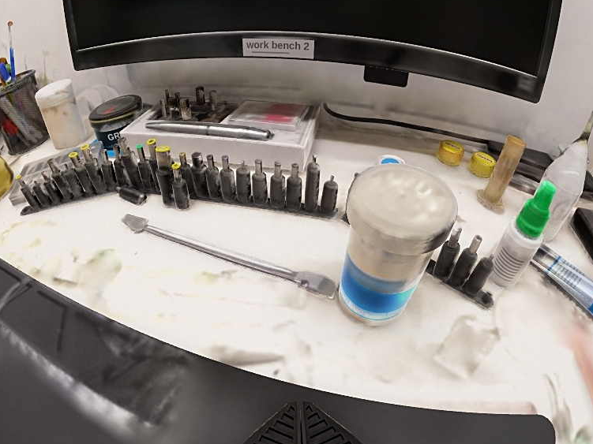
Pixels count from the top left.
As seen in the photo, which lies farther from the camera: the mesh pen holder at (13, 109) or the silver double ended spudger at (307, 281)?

The mesh pen holder.

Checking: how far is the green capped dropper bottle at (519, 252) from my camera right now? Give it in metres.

0.173 metres.

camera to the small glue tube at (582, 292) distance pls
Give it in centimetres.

17.0 centimetres.

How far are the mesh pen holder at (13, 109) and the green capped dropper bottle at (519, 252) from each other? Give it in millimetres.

565 millimetres.

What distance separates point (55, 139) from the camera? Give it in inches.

12.7 inches.

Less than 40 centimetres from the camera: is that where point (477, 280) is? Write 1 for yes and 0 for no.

1

